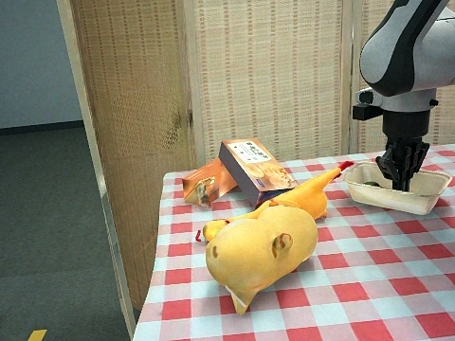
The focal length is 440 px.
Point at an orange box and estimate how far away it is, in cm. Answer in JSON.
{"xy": [208, 189], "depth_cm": 92.0}
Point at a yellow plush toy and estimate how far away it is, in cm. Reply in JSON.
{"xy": [238, 260], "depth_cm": 57.1}
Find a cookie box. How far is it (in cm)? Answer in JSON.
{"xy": [273, 183], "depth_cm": 86.3}
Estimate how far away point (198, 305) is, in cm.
62.3
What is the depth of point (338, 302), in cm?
59.9
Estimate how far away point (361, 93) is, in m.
0.808
